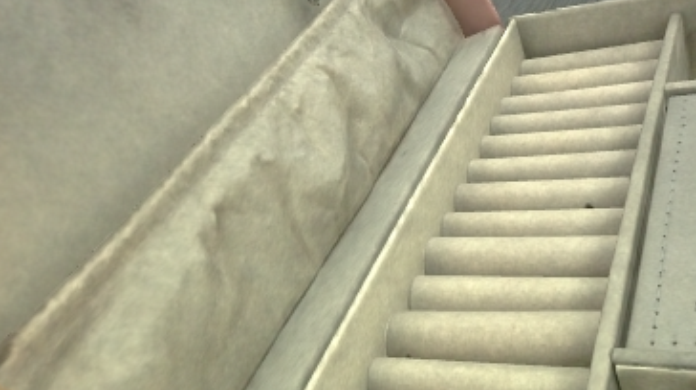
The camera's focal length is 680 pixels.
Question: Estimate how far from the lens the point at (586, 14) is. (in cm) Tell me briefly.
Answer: It's 25.5 centimetres away.

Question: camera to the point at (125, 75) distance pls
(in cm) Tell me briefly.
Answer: I'd say 17.2 centimetres.

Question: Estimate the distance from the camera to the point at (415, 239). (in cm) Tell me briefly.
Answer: 19.9 centimetres or so.

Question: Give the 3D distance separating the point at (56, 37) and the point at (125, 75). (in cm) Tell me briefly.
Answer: Close to 1.7 centimetres.

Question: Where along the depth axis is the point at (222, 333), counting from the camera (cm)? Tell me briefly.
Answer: Depth: 16.8 centimetres.

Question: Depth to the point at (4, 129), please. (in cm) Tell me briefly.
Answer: The point at (4, 129) sits about 14.9 centimetres away.

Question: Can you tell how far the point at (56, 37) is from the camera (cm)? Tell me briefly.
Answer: 16.1 centimetres, roughly.

